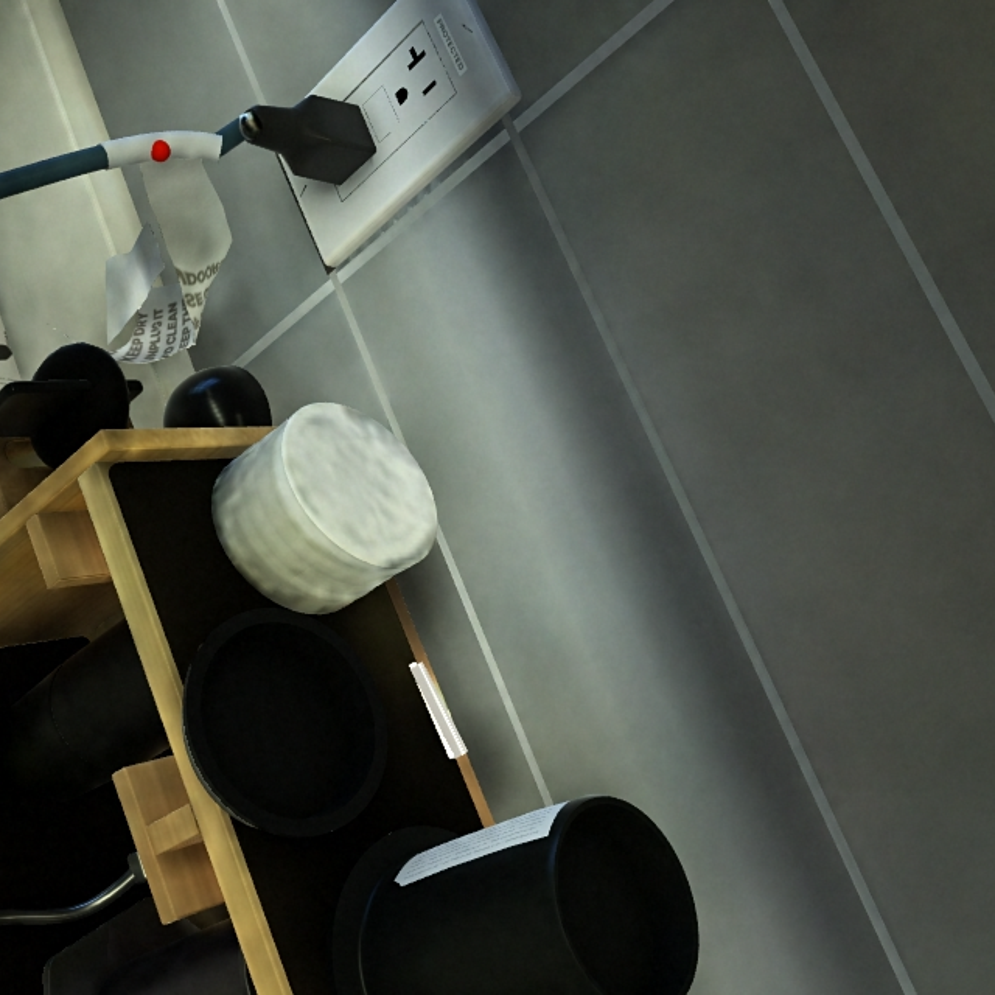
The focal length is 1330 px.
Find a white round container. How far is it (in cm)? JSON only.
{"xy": [319, 492], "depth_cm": 44.1}
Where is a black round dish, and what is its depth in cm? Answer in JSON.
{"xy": [310, 726], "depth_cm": 44.3}
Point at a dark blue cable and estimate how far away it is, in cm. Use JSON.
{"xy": [13, 185], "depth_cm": 44.4}
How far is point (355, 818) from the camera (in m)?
0.44
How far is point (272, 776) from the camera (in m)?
0.42
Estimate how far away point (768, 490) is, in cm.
43.4
